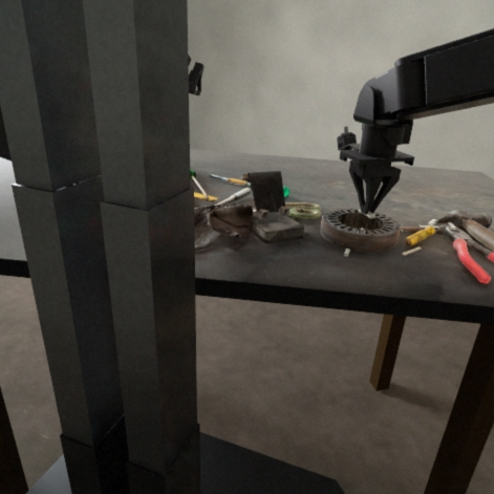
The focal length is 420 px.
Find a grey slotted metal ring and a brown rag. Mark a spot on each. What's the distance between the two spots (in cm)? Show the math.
Grey slotted metal ring: pixel (334, 232), depth: about 67.4 cm
Brown rag: pixel (231, 224), depth: about 67.6 cm
Difference across the image: about 16.6 cm
Depth difference = 67.6 - 67.4 = 0.2 cm
Distance = sqrt(difference across the image^2 + depth difference^2) = sqrt(16.6^2 + 0.2^2) = 16.6 cm
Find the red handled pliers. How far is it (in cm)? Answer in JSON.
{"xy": [459, 242], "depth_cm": 68.0}
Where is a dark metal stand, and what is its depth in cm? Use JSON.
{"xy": [264, 190], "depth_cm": 70.1}
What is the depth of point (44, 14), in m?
0.318
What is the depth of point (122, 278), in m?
0.366
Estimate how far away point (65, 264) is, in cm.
38.6
